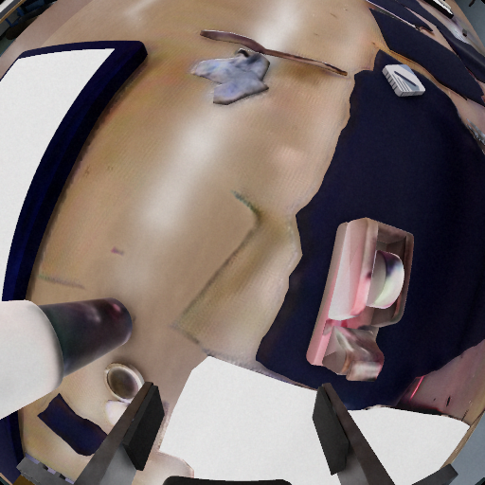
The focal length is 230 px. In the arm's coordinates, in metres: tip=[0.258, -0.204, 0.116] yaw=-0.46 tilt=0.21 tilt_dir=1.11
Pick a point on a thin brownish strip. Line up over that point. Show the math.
Thin brownish strip: at (244, 42)
Spot straight below the gripper: (239, 339)
Error right in the picture ≈ 0.006 m
Error up in the picture ≈ 0.405 m
Picture right, in the arm's axes = (cos(yaw), sin(yaw)) = (cos(-0.46), sin(-0.46)) = (0.896, -0.444)
Picture up, in the arm's axes = (-sin(yaw), cos(yaw)) = (0.444, 0.896)
Move = error right × picture right + error up × picture up = 0.006 × (0.896, -0.444) + 0.405 × (0.444, 0.896) = (0.185, 0.360) m
Goal = tip + move = (0.258, -0.204) + (0.185, 0.360) = (0.443, 0.156) m
Distance to move = √(0.185² + 0.360²) = 0.405 m
Lined up already (within 0.02 m)? 0.405 ≥ 0.02, so no
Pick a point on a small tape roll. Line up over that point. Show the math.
Small tape roll: at (120, 372)
Spot straight below the gripper: (239, 339)
Error right in the picture ≈ -0.134 m
Error up in the picture ≈ -0.050 m
Picture right, in the arm's axes = (cos(yaw), sin(yaw)) = (cos(-0.46), sin(-0.46)) = (0.896, -0.444)
Picture up, in the arm's axes = (-sin(yaw), cos(yaw)) = (0.444, 0.896)
Move = error right × picture right + error up × picture up = -0.134 × (0.896, -0.444) + (-0.050) × (0.444, 0.896) = (-0.142, 0.015) m
Goal = tip + move = (0.258, -0.204) + (-0.142, 0.015) = (0.116, -0.189) m
Distance to move = √((-0.142)² + 0.015²) = 0.143 m
Lined up already (within 0.02 m)? 0.143 ≥ 0.02, so no
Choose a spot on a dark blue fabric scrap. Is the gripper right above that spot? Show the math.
Dark blue fabric scrap: at (72, 430)
Spot straight below the gripper: (239, 339)
Error right in the picture ≈ -0.248 m
Error up in the picture ≈ -0.180 m
Picture right, in the arm's axes = (cos(yaw), sin(yaw)) = (cos(-0.46), sin(-0.46)) = (0.896, -0.444)
Picture up, in the arm's axes = (-sin(yaw), cos(yaw)) = (0.444, 0.896)
Move = error right × picture right + error up × picture up = -0.248 × (0.896, -0.444) + (-0.180) × (0.444, 0.896) = (-0.302, -0.051) m
Goal = tip + move = (0.258, -0.204) + (-0.302, -0.051) = (-0.044, -0.255) m
Distance to move = √((-0.302)² + (-0.051)²) = 0.306 m
Lined up (within 0.02 m)? 0.306 ≥ 0.02, so no
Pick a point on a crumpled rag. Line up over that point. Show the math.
Crumpled rag: at (244, 70)
Spot straight below the gripper: (239, 339)
Error right in the picture ≈ 0.006 m
Error up in the picture ≈ 0.331 m
Picture right, in the arm's axes = (cos(yaw), sin(yaw)) = (cos(-0.46), sin(-0.46)) = (0.896, -0.444)
Picture up, in the arm's axes = (-sin(yaw), cos(yaw)) = (0.444, 0.896)
Move = error right × picture right + error up × picture up = 0.006 × (0.896, -0.444) + 0.331 × (0.444, 0.896) = (0.152, 0.294) m
Goal = tip + move = (0.258, -0.204) + (0.152, 0.294) = (0.410, 0.090) m
Distance to move = √(0.152² + 0.294²) = 0.331 m
Lined up already (within 0.02 m)? 0.331 ≥ 0.02, so no
